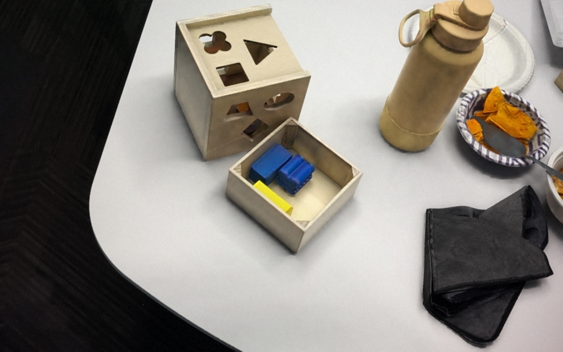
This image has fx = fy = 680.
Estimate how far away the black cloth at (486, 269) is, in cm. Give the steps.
Real size ≈ 17.8 cm
Opposite edges: (472, 207), (500, 331)
Size in pixels = √((500 − 472)² + (331 − 207)²) = 127 px
Distance from the camera = focal length × real size ÷ size in pixels = 680 × 17.8 ÷ 127 = 95.3 cm
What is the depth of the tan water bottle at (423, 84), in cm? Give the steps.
Real size ≈ 8.8 cm
Opposite edges: (400, 71), (455, 102)
Size in pixels = √((455 − 400)² + (102 − 71)²) = 63 px
Distance from the camera = focal length × real size ÷ size in pixels = 680 × 8.8 ÷ 63 = 95.0 cm
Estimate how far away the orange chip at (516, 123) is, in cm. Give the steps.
Real size ≈ 6.6 cm
Opposite edges: (498, 110), (532, 135)
Size in pixels = √((532 − 498)² + (135 − 110)²) = 42 px
Distance from the camera = focal length × real size ÷ size in pixels = 680 × 6.6 ÷ 42 = 106.9 cm
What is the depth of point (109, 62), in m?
1.995
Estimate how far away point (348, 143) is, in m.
1.022
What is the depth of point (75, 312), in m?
1.566
